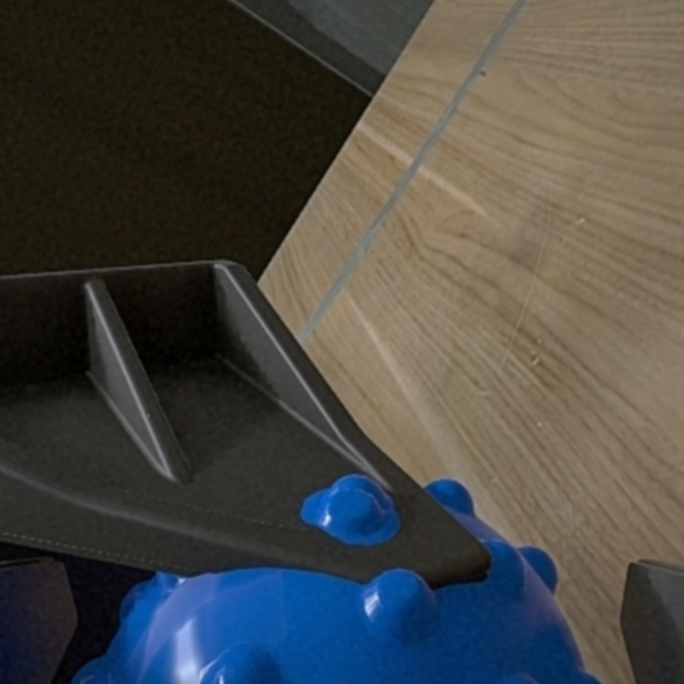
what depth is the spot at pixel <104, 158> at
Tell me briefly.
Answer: The camera is 188.9cm from the spot at pixel <104, 158>.
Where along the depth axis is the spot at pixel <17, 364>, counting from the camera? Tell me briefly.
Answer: Approximately 13.0cm.
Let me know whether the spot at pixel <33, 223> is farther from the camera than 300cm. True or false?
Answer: False.
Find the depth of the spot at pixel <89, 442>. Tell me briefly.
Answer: It's about 10.9cm away.
